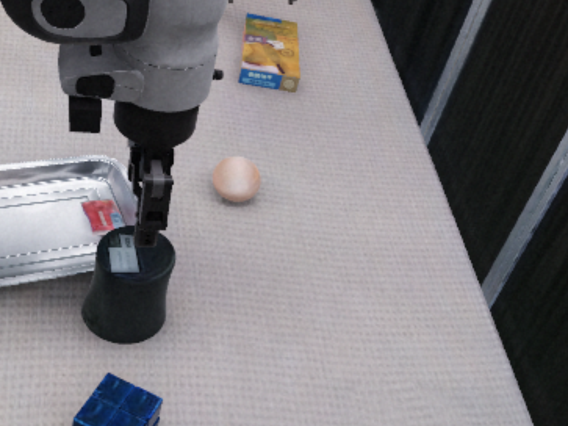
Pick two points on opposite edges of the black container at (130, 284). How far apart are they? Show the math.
Physical span ≈ 7.7 cm
Edges: (92, 276), (165, 294)
Span in the image = √((165 − 92)² + (294 − 276)²) = 75 px
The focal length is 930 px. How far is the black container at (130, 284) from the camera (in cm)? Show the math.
Distance from the camera = focal length × physical span / span in the image = 930 × 7.7 / 75 = 95.5 cm
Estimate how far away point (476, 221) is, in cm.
190.6
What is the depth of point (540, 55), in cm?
170.5
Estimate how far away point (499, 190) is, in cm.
181.6
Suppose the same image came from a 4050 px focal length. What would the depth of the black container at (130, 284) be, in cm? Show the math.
Distance from the camera = focal length × physical span / span in the image = 4050 × 7.7 / 75 = 415.8 cm
